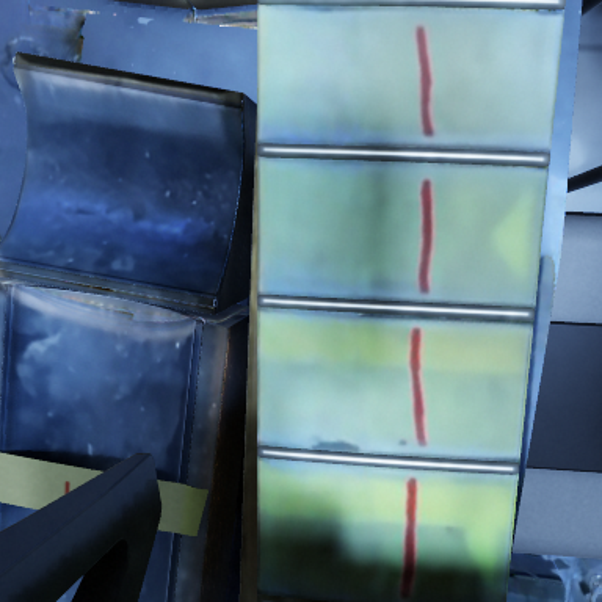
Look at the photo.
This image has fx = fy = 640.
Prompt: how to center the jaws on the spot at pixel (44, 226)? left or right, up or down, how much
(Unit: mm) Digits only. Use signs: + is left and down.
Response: [+94, -21]

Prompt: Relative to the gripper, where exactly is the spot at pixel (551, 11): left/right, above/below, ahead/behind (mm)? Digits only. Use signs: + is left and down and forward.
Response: [-24, -77, +26]

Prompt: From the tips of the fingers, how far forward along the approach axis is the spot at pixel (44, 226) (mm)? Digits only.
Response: 71

